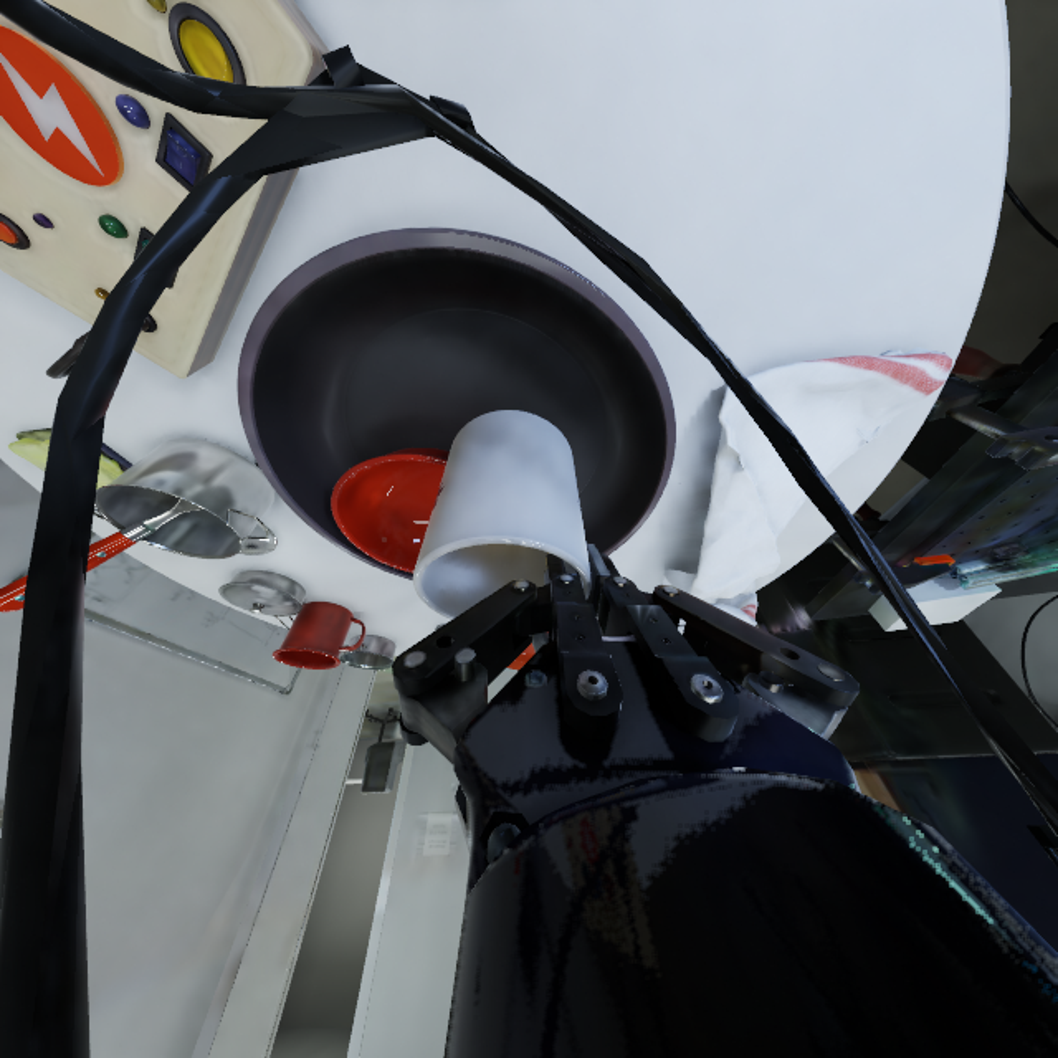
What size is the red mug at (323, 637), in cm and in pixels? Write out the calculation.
Physical size ≈ 11.4 cm
Edge pixels: (305, 667), (343, 606)
Apparent size = √((343 − 305)² + (667 − 606)²) = 72 px
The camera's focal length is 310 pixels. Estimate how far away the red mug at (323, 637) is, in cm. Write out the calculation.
Depth = focal length × physical size ÷ apparent size = 310 × 11.4 ÷ 72 = 49.1 cm
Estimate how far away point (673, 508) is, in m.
0.359
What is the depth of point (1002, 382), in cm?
28.5
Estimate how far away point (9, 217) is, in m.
0.150
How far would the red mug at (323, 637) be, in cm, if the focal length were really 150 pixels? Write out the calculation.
Depth = focal length × physical size ÷ apparent size = 150 × 11.4 ÷ 72 = 23.8 cm
